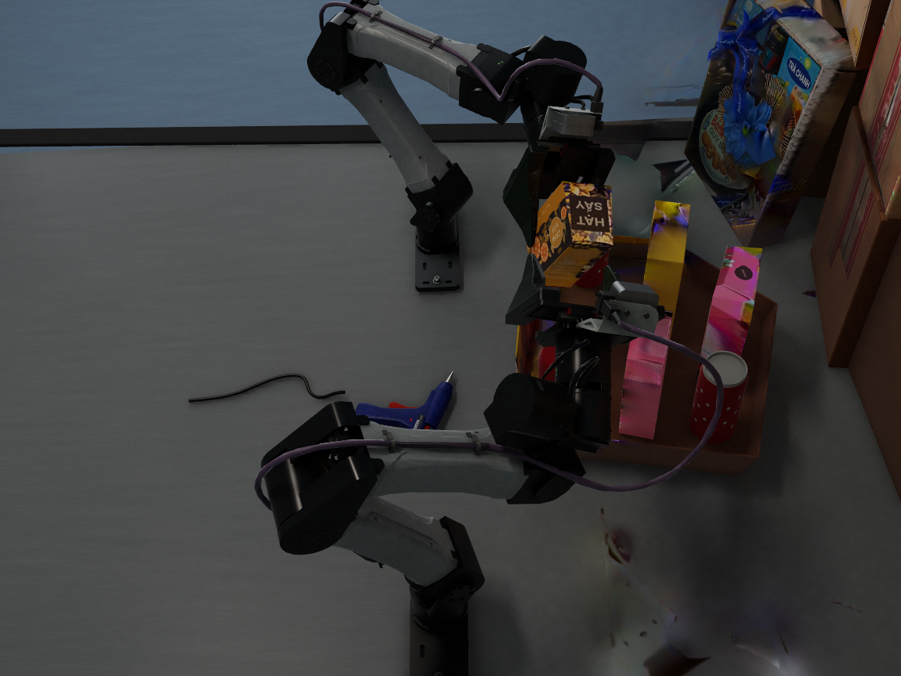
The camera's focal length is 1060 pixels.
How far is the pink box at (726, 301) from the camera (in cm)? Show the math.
Actual size ≈ 5.0 cm
Edge pixels: (712, 299), (753, 307)
Size in the image = √((753 − 712)² + (307 − 299)²) = 42 px
Distance = focal length × actual size ÷ size in the image = 1060 × 5.0 ÷ 42 = 126.2 cm
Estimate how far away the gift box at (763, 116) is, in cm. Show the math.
Actual size ≈ 35.9 cm
Edge pixels: (727, 221), (804, 0)
Size in the image = √((804 − 727)² + (221 − 0)²) = 234 px
Distance = focal length × actual size ÷ size in the image = 1060 × 35.9 ÷ 234 = 162.6 cm
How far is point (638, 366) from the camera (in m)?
1.293
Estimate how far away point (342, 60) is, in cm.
144.9
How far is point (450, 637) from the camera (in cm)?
125.9
